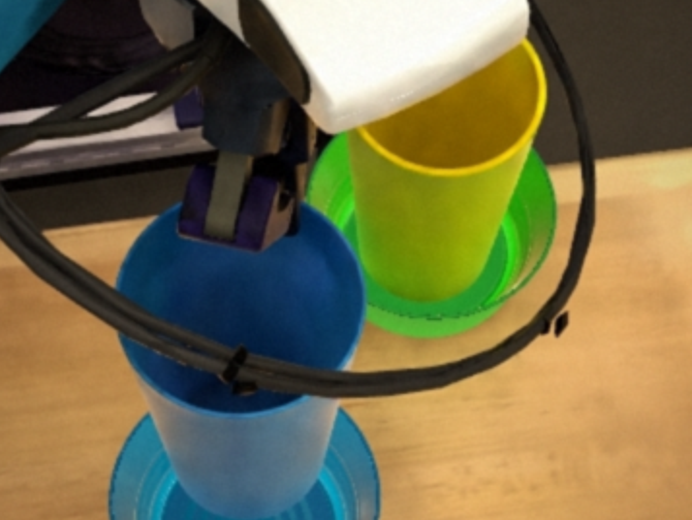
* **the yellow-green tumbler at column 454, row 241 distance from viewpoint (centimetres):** 87
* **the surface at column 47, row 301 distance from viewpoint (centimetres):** 94
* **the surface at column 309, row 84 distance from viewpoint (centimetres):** 49
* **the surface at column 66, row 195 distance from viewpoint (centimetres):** 204
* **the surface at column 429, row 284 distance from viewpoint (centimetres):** 92
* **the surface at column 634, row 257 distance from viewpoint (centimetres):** 96
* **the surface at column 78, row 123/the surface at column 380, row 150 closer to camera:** surface at column 78, row 123
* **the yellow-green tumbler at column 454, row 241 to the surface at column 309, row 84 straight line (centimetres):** 38
